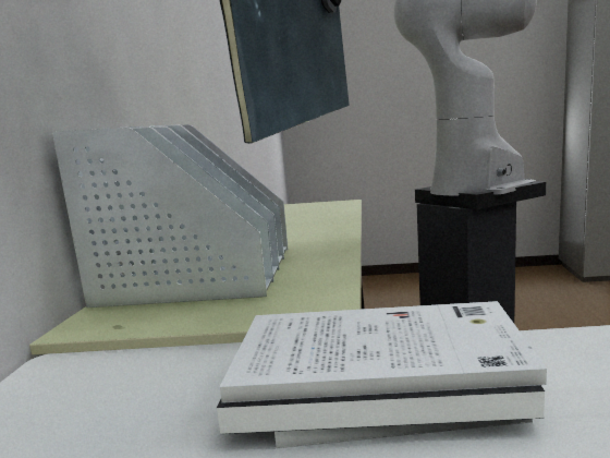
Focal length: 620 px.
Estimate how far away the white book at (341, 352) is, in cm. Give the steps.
Physical span: about 25.6 cm
Edges: (233, 359), (528, 342)
Span in the image = sqrt((528 - 233)^2 + (359 - 342)^2) = 295 px
Distance = focal length * physical span / span in the image = 620 * 25.6 / 295 = 53.8 cm
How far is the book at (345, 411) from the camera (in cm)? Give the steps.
Physical span: about 25.4 cm
Edges: (218, 417), (544, 402)
Span in the image = sqrt((544 - 218)^2 + (417 - 402)^2) = 326 px
Distance = focal length * physical span / span in the image = 620 * 25.4 / 326 = 48.3 cm
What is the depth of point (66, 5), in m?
0.905
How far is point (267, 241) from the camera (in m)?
0.934
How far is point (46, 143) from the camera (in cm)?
82.0
